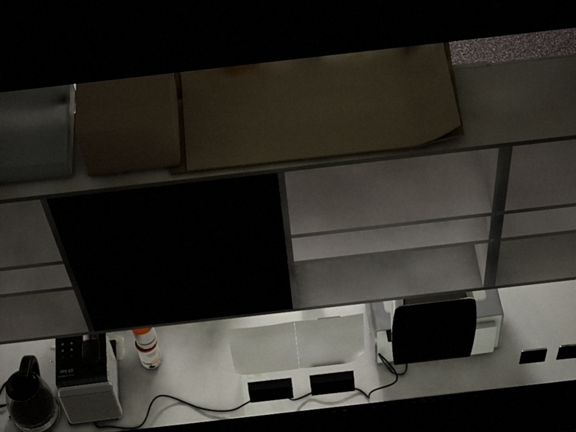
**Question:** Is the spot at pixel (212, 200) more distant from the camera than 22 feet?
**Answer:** no

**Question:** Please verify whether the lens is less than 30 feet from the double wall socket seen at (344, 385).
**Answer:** yes

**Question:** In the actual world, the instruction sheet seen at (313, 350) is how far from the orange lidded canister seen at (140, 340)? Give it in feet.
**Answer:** about 2.2 feet

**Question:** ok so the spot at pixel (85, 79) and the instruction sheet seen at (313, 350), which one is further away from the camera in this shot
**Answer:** the instruction sheet seen at (313, 350)

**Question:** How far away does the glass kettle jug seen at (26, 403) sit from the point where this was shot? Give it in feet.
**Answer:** about 14.1 feet

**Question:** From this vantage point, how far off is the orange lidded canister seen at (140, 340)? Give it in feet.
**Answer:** about 14.5 feet

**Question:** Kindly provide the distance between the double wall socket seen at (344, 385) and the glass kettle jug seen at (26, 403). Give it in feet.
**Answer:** about 3.5 feet

